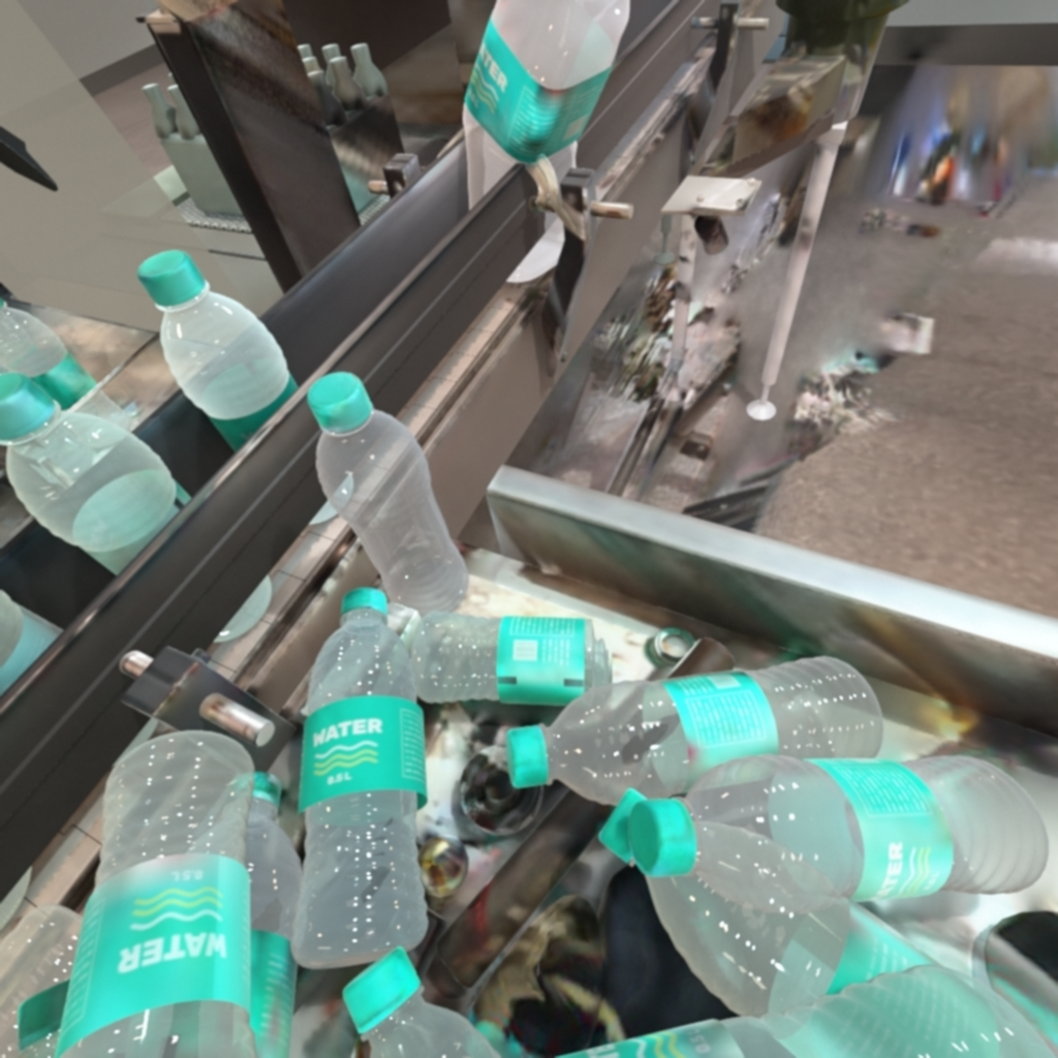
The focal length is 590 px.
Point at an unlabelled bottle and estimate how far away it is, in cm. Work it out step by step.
Pixel: (423, 558)
Edges: (354, 531), (434, 497)
Span in pixels = sqrt((434 - 354)^2 + (531 - 497)^2) = 87 px
Real span ≈ 5.6 cm
Distance from the camera = focal length * real span / span in pixels = 590 * 5.6 / 87 = 38.0 cm
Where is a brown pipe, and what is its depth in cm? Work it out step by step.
Pixel: (527, 864)
Edges: (502, 865), (543, 899)
Span in pixels = sqrt((543 - 502)^2 + (899 - 865)^2) = 53 px
Real span ≈ 2.9 cm
Distance from the camera = focal length * real span / span in pixels = 590 * 2.9 / 53 = 32.3 cm
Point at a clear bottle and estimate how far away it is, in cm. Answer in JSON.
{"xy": [76, 493], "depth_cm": 29.9}
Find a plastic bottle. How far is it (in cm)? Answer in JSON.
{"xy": [897, 817], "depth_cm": 26.9}
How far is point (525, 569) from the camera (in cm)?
48.6
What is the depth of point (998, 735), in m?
0.37
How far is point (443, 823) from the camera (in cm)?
37.8
